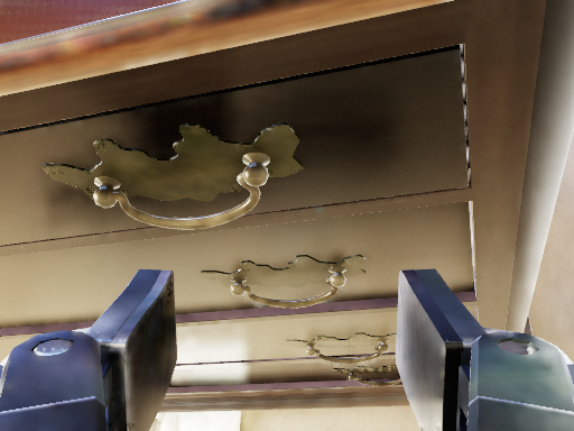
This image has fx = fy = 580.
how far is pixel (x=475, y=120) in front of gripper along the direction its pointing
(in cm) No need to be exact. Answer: 7 cm
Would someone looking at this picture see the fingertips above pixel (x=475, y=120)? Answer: no
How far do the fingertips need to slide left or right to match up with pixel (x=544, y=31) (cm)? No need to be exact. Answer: right by 7 cm
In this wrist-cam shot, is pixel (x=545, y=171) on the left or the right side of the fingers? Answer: right
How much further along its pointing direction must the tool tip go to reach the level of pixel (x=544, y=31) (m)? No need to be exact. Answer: 0.04 m
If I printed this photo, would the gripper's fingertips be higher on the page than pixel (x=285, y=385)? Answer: yes
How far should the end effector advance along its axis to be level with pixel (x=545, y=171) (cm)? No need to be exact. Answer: 10 cm
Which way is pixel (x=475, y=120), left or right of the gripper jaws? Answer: right
